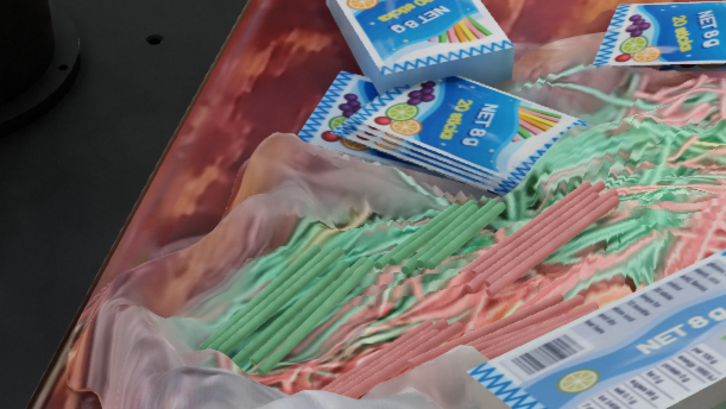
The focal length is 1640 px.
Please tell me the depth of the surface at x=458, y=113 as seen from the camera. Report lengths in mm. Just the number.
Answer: 771
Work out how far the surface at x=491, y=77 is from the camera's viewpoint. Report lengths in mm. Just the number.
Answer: 810
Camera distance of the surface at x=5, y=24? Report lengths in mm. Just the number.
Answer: 1089
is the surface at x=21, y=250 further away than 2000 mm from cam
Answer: No.
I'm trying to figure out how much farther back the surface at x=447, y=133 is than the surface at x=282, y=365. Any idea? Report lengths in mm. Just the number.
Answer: 128
